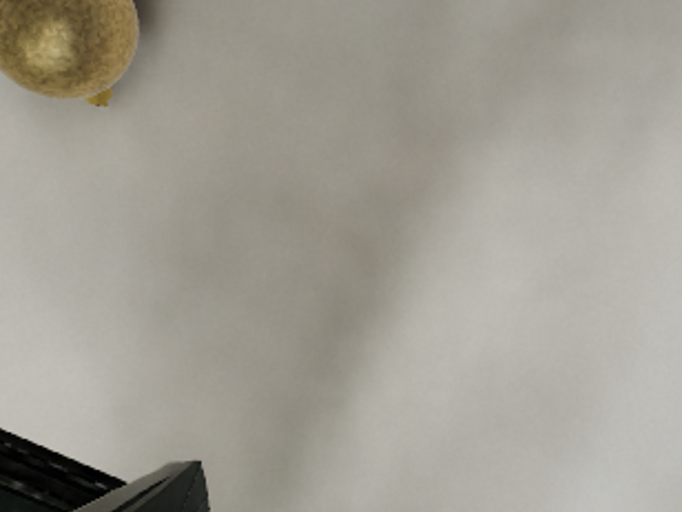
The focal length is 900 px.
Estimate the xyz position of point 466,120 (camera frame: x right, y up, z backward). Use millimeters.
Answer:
(37, 39, -262)

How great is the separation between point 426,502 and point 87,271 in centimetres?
13.3

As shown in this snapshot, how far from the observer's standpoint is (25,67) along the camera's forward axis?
0.775ft

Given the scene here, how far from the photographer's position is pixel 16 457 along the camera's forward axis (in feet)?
1.094

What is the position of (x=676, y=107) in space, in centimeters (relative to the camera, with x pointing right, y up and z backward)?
(9.6, 4.3, -25.3)

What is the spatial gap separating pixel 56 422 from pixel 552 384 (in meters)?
0.164

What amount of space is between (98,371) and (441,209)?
0.124 m

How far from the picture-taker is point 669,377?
0.278m

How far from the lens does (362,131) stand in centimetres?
26.6

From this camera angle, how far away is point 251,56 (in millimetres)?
264

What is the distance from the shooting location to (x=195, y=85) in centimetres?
26.8

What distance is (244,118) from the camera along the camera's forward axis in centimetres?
26.9

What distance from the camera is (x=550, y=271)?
0.892ft

